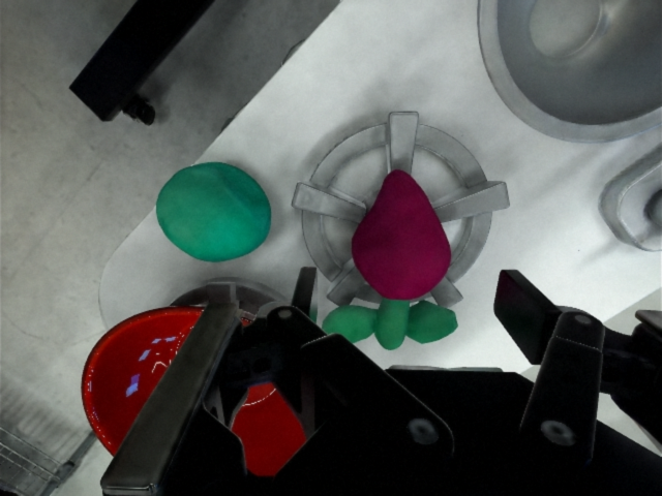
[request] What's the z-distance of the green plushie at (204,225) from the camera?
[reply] It's roughly 21.0 cm from the lens.
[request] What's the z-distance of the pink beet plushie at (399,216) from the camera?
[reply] It's roughly 20.0 cm from the lens.
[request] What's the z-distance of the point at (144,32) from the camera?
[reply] It's roughly 54.2 cm from the lens.
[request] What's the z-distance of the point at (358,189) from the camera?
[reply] It's roughly 24.6 cm from the lens.
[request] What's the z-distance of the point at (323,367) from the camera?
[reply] It's roughly 8.7 cm from the lens.
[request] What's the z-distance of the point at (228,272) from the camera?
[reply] It's roughly 28.3 cm from the lens.
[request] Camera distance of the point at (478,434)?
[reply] Roughly 7.5 cm from the viewpoint.
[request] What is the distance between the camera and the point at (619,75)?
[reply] Roughly 26.2 cm from the viewpoint.
